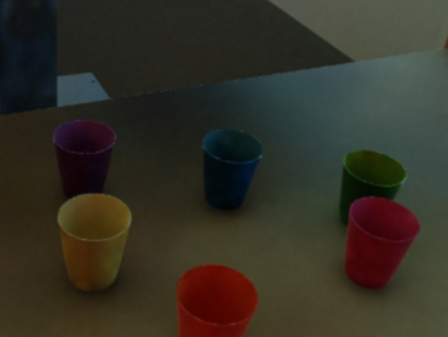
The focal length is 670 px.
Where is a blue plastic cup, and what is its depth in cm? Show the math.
Location: (224, 156)
Edges: (232, 129), (232, 209)
Span in the image = 209 - 129 = 80 px
Physical span ≈ 10.4 cm
Depth = focal length × physical span / span in the image = 670 × 10.4 / 80 = 87.1 cm
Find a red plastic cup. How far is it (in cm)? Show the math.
Location: (208, 304)
Edges: (176, 302), (257, 302)
Span in the image = 257 - 176 = 81 px
Physical span ≈ 7.8 cm
Depth = focal length × physical span / span in the image = 670 × 7.8 / 81 = 64.5 cm
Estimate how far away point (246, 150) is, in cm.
87.6
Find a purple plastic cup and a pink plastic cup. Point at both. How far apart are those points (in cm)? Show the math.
Purple plastic cup: at (91, 167), depth ≈ 81.3 cm
Pink plastic cup: at (371, 257), depth ≈ 73.3 cm
Offset across the image ≈ 33.0 cm
Depth offset = 81.3 - 73.3 = 8.0 cm
Straight-line distance = √(offset across the image² + depth offset²) = √(33.0² + 8.0²) = 34.0 cm
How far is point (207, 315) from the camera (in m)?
0.679
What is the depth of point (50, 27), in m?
1.526
